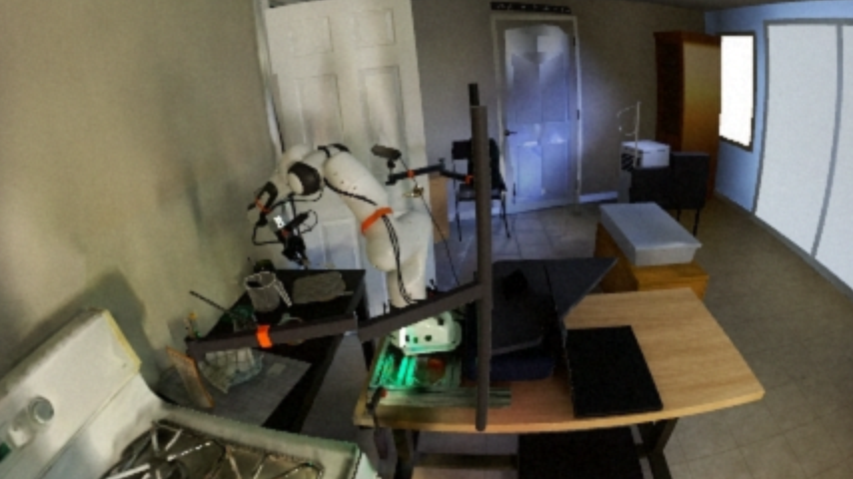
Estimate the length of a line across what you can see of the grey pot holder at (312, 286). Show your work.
Real size: about 20.9 cm
Edges: (294, 292), (343, 282)
Size in the image = sqrt((343 - 294)^2 + (292 - 282)^2) = 50 px
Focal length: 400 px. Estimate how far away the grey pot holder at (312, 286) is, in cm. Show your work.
Distance from the camera = focal length * real size / size in the image = 400 * 20.9 / 50 = 167.2 cm
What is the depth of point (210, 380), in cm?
109.0
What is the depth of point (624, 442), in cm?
121.2
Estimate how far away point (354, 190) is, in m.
1.059
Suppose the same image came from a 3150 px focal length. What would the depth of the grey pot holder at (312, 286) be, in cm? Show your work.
Distance from the camera = focal length * real size / size in the image = 3150 * 20.9 / 50 = 1316.7 cm
